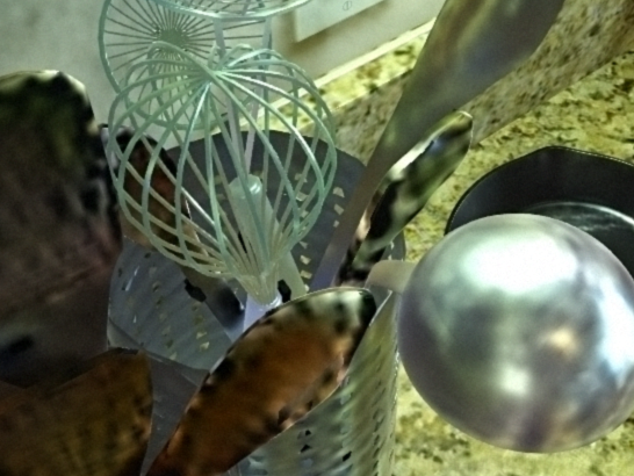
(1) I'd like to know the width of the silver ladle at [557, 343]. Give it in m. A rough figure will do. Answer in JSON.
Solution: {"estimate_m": 0.08}
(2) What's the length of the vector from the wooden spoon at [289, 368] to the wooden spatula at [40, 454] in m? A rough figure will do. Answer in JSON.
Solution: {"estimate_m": 0.08}
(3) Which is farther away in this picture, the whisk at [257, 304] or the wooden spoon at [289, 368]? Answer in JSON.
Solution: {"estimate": "whisk"}
